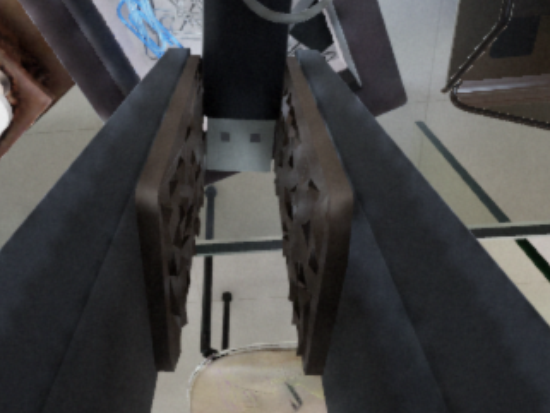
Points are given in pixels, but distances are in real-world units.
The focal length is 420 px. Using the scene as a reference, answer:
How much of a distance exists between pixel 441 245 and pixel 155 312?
0.03 m

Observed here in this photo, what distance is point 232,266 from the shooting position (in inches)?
48.02

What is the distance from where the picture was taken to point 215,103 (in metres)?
0.07

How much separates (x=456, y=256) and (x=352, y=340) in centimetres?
1.2

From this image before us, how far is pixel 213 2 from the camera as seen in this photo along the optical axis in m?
0.06

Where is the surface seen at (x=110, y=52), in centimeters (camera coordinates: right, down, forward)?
(-4.8, -4.5, 11.0)

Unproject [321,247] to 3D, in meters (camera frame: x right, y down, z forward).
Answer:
(0.004, 0.003, 0.040)

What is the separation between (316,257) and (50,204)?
25 mm

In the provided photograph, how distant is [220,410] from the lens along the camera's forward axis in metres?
0.79

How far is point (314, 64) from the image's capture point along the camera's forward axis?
0.07 m

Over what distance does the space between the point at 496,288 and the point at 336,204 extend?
13 millimetres

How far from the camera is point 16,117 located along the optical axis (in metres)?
0.12

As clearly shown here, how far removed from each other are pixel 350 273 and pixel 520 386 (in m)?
0.02

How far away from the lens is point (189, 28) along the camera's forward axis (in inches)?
5.00

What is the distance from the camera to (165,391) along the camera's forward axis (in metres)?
1.55

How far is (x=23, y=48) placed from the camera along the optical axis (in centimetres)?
13.0

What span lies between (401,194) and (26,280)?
0.03 metres

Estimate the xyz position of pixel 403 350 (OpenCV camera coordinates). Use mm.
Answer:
(7, 8, 27)
